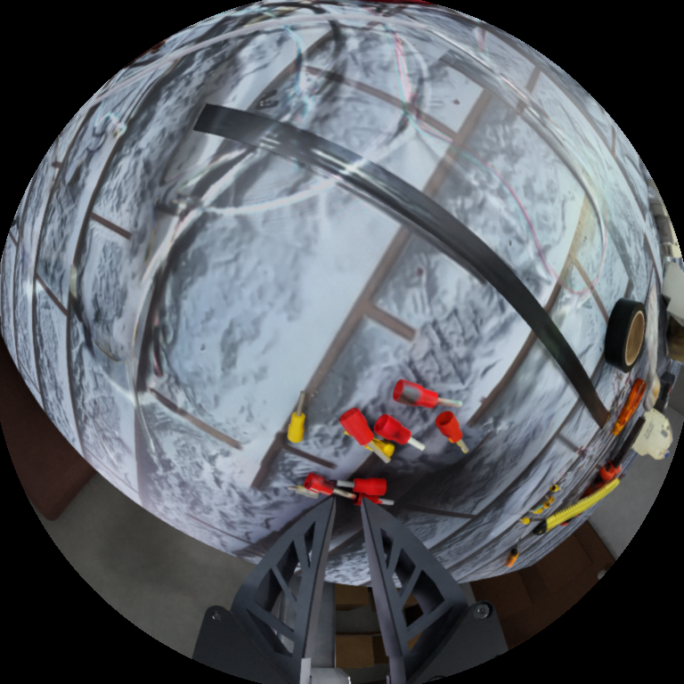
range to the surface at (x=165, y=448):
12.2 centimeters
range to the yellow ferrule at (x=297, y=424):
10.7 centimeters
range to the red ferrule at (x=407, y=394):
9.8 centimeters
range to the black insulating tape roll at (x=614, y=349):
9.5 centimeters
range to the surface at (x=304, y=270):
9.3 centimeters
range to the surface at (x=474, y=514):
14.8 centimeters
